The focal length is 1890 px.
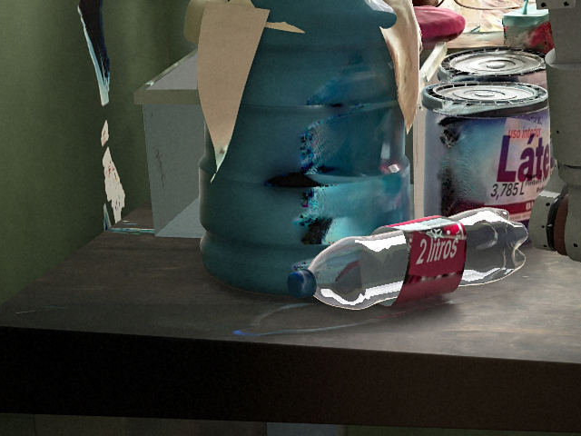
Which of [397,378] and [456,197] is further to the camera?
[456,197]

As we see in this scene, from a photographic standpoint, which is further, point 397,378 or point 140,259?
point 140,259

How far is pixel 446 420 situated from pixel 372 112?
39.5 cm

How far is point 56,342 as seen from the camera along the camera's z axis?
2.158 metres

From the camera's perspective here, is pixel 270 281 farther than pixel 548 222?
Yes

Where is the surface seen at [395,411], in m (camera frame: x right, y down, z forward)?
(0.116, 0.214, 2.082)

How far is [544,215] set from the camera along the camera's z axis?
80.72 inches

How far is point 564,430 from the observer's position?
204.2 cm

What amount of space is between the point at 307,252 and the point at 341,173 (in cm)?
10.2

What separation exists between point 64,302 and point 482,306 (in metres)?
0.498

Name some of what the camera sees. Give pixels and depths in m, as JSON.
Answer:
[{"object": "cream cloth", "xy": [224, 32], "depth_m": 2.192}, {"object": "clear soda bottle", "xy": [387, 263], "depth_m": 2.181}]

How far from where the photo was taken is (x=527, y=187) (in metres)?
2.498

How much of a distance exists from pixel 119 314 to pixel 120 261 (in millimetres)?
249

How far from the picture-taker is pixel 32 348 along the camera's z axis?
216.7 cm

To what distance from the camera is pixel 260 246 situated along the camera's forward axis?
2259 millimetres

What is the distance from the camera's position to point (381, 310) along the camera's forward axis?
7.308 ft

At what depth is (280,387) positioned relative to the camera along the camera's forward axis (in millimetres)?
2107

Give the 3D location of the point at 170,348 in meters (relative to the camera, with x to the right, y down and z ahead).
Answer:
(-0.135, 0.146, 2.126)
